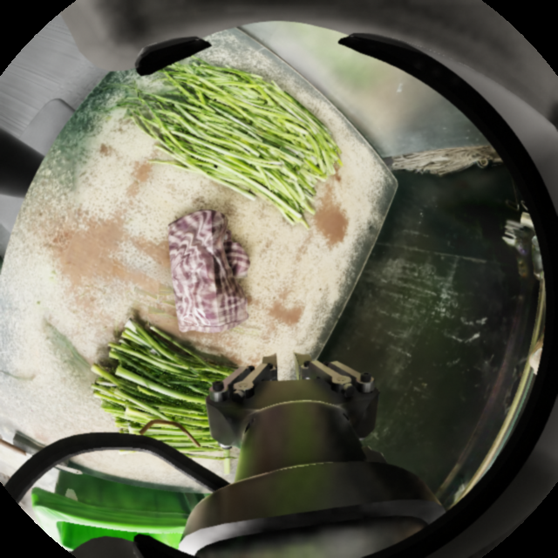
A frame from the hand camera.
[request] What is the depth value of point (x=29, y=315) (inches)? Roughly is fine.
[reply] About 9 inches
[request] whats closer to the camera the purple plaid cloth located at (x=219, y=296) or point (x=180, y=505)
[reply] The purple plaid cloth located at (x=219, y=296)
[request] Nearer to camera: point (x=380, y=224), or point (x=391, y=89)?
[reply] Point (x=391, y=89)
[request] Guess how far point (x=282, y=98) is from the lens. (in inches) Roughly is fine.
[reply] About 12 inches
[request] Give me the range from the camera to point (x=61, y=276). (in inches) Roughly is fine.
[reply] About 10 inches
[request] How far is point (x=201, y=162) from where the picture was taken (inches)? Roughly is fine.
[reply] About 12 inches
